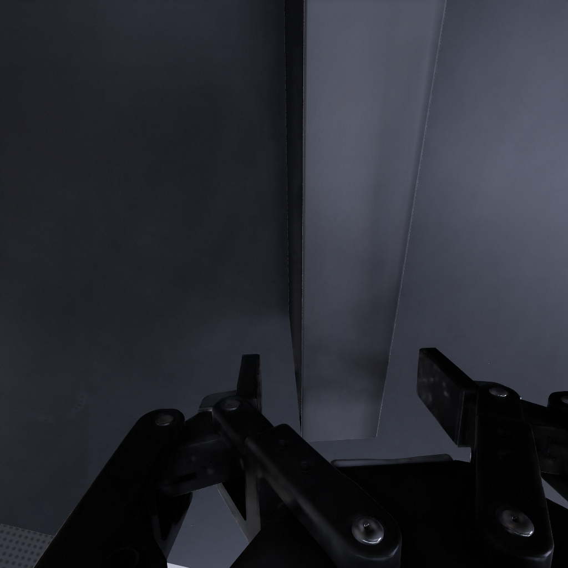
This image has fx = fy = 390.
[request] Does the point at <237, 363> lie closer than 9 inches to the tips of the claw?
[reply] Yes
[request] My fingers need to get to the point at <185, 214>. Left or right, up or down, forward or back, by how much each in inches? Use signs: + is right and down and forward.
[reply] -2.9, -2.4, +2.6
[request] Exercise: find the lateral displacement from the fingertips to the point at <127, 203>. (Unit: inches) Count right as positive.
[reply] -4.1
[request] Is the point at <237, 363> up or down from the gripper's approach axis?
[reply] down
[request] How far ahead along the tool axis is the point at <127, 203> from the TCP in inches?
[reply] 2.5
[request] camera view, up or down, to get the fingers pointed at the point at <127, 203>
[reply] up
